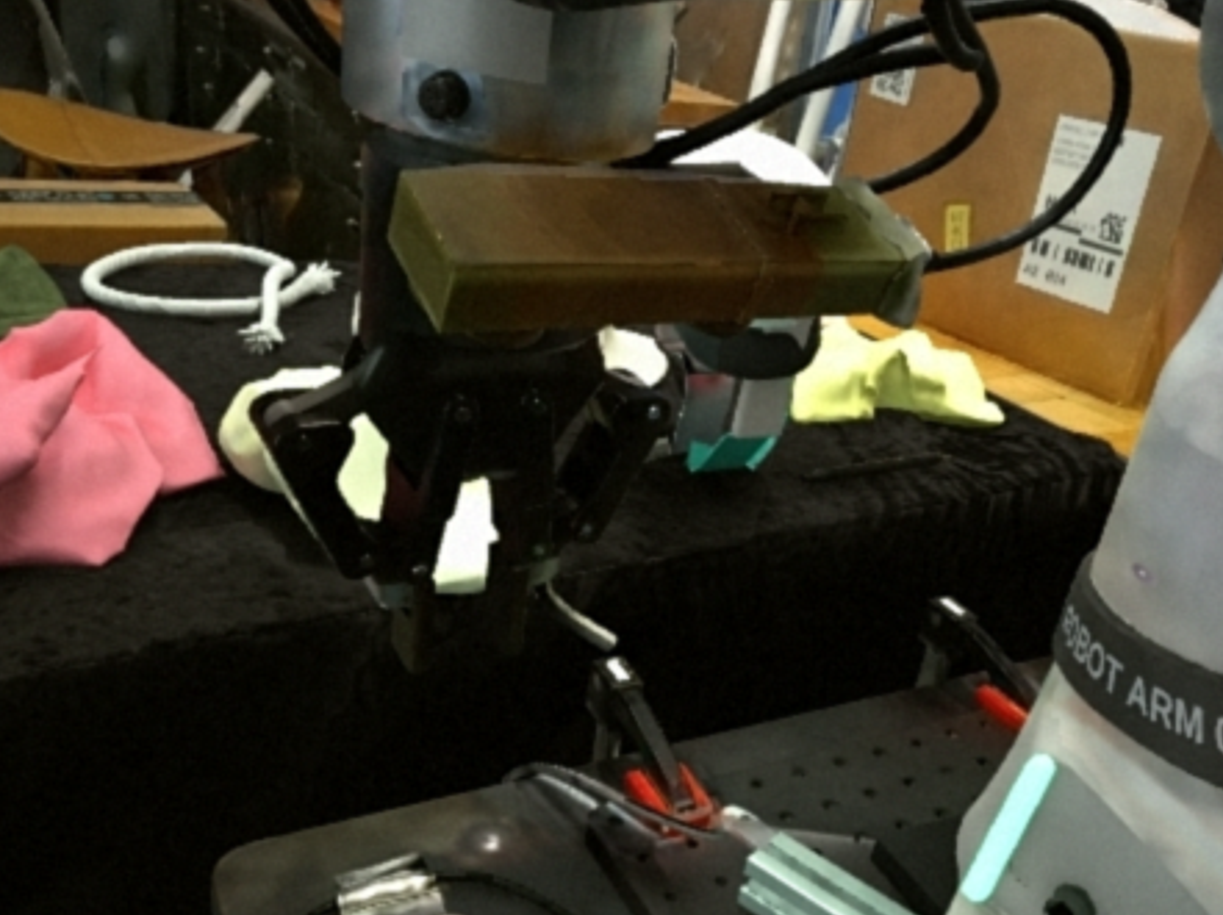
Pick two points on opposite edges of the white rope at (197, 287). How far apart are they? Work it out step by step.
True size ≈ 15.9 cm
Edge pixels: (92, 264), (287, 307)
Size in the image = √((287 − 92)² + (307 − 264)²) = 200 px
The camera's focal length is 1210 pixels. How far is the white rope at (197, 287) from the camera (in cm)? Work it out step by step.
Depth = focal length × true size ÷ size in the image = 1210 × 15.9 ÷ 200 = 96.2 cm
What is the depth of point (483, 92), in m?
0.30
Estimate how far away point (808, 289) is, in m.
0.31
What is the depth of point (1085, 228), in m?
1.10
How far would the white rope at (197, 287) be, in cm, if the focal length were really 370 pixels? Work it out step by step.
Depth = focal length × true size ÷ size in the image = 370 × 15.9 ÷ 200 = 29.4 cm
